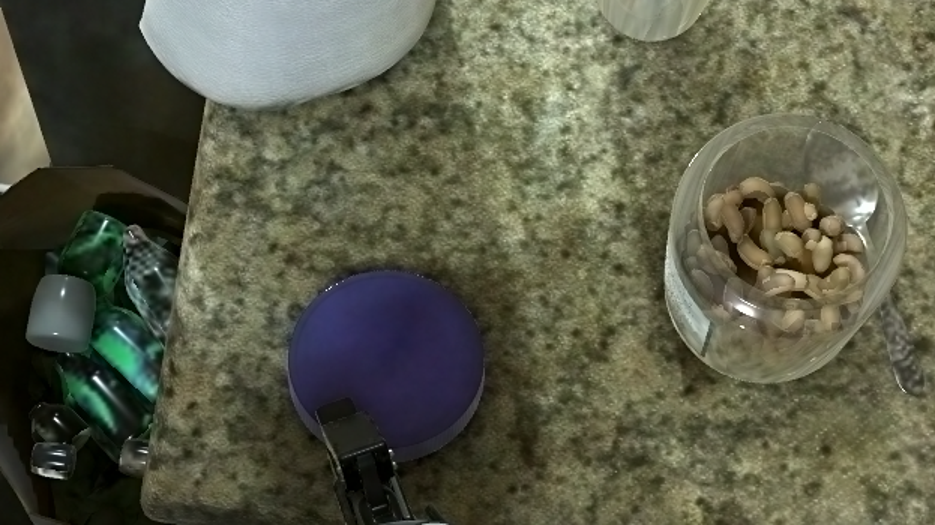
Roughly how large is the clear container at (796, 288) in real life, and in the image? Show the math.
Real size ≈ 12.9 cm
Opposite edges: (686, 168), (864, 320)
Size in pixels = √((864 − 686)² + (320 − 168)²) = 234 px
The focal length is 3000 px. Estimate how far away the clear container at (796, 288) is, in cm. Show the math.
Distance = focal length × real size ÷ size in pixels = 3000 × 12.9 ÷ 234 = 165.4 cm
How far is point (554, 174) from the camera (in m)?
1.798
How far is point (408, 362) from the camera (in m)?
1.724
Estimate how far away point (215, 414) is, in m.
1.740
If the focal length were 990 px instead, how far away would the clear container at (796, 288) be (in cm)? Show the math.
Distance = focal length × real size ÷ size in pixels = 990 × 12.9 ÷ 234 = 54.6 cm
